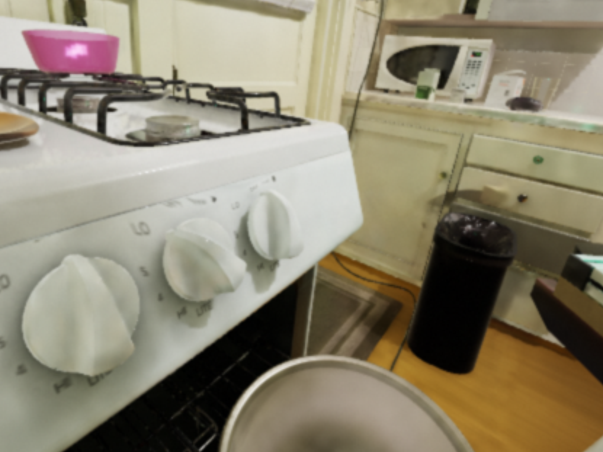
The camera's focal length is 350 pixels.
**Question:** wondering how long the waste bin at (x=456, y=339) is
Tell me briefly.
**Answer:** Somewhere around 0.59 meters.

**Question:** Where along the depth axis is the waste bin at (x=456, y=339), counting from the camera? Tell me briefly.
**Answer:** Around 1.20 meters.

